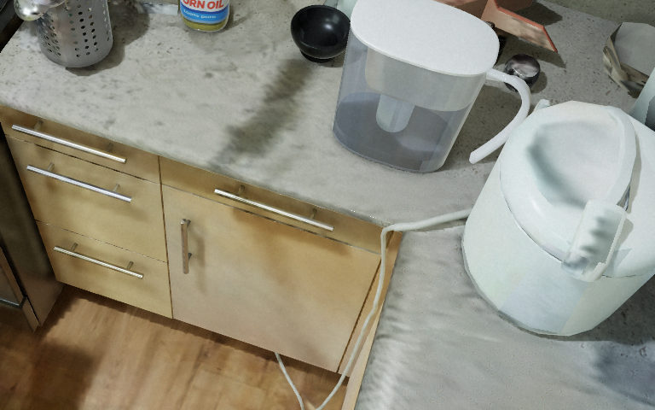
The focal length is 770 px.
Q1. Guess how far the water filter pitcher at <379, 106> is from the lens.
A1. 114 centimetres

Q2. is the water jug lid at <421, 46> closer than 70 centimetres to the camera
(Y/N)
A2. N

Q3. I'd like the distance from the camera to the spot at pixel <289, 243>.
A3. 140 centimetres

